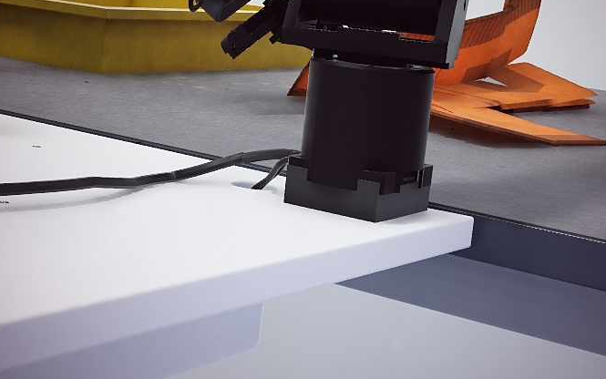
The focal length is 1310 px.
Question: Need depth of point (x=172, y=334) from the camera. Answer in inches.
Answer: 20.9

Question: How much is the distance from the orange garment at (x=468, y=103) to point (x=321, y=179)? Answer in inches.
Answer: 19.7

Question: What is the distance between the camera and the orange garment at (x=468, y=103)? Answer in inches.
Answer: 43.4

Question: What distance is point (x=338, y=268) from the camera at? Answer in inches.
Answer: 21.7

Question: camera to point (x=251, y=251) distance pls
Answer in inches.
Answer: 20.5

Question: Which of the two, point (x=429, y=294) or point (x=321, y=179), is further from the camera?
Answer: point (x=429, y=294)

